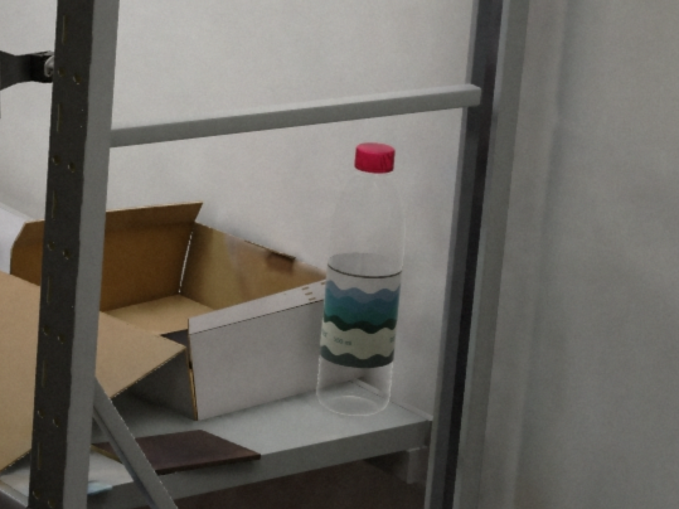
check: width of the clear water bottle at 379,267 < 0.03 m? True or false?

False.

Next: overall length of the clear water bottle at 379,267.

About 0.20 m.

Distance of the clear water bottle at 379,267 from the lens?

About 2.40 m.

